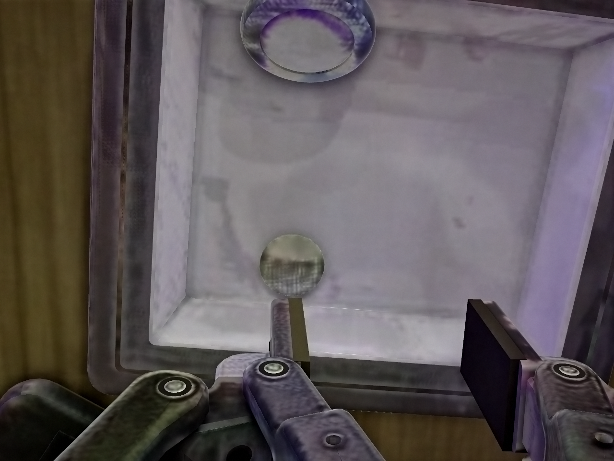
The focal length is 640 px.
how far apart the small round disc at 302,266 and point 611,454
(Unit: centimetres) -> 12.7
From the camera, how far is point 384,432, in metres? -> 0.236
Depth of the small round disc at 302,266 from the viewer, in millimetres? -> 210
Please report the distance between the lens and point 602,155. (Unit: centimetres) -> 18.8
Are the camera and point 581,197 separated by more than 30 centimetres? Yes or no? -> No.
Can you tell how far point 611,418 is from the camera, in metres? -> 0.103
